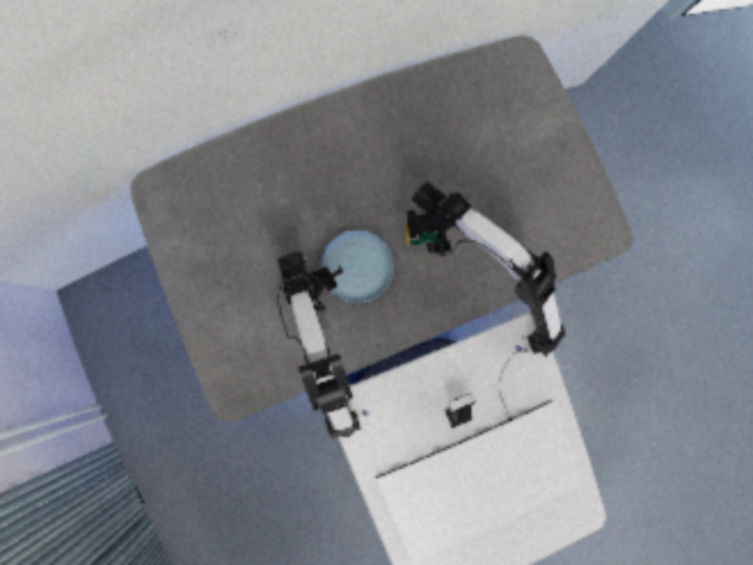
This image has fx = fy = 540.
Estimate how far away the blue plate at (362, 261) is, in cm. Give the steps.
True size ≈ 19.4 cm
Edge pixels: (342, 233), (374, 297)
Size in pixels = sqrt((374 - 342)^2 + (297 - 233)^2) = 72 px
Distance = focal length * true size / size in pixels = 540 * 19.4 / 72 = 145.5 cm
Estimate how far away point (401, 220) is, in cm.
148.8
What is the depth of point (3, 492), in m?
1.25
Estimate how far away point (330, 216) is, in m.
1.48
